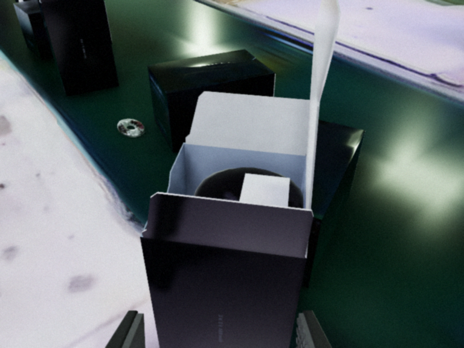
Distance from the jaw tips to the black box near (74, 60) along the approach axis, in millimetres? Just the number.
327
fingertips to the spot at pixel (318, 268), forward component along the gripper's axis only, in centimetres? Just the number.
10.1
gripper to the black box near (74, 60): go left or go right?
left
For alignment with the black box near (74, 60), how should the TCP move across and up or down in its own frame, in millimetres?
left 189, up 154
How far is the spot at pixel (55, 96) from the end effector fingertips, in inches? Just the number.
16.7
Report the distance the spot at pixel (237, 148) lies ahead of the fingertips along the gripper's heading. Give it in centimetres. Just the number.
3.7
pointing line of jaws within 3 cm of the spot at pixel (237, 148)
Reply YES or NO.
NO
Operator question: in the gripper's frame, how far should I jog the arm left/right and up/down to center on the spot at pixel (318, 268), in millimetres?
right 70, down 18
